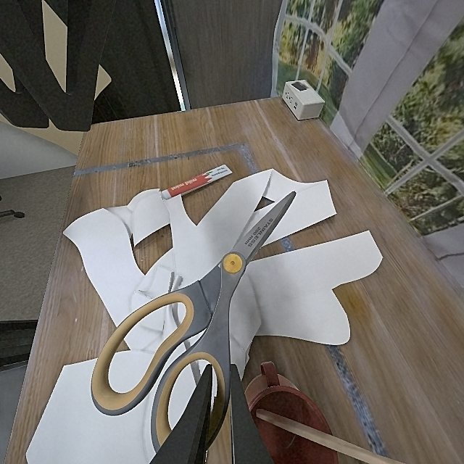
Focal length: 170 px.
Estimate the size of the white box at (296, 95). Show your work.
Real size ≈ 15.3 cm
Opposite edges: (285, 83), (316, 117)
Size in the image = √((316 - 285)² + (117 - 83)²) = 46 px
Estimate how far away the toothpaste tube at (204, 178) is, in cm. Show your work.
Real size ≈ 18.2 cm
Opposite edges: (162, 197), (229, 168)
Size in the image = √((229 - 162)² + (197 - 168)²) = 73 px
Depth = focal length · real size / size in the image = 170 · 18.2 / 73 = 42.4 cm
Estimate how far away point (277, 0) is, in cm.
99.7
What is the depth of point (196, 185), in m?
0.39
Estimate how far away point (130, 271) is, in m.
0.31
